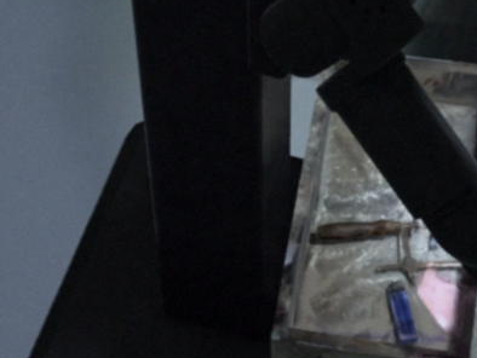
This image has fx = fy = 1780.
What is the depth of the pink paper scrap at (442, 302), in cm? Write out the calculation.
True span ≈ 8.6 cm
Endpoints: (419, 280), (464, 323)
Span in the image = sqrt((464 - 419)^2 + (323 - 280)^2) = 62 px
Distance from the camera = focal length * true span / span in the image = 1780 * 8.6 / 62 = 246.9 cm
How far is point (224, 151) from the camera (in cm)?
231.6
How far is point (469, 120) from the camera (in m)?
2.498
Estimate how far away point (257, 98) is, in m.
2.202
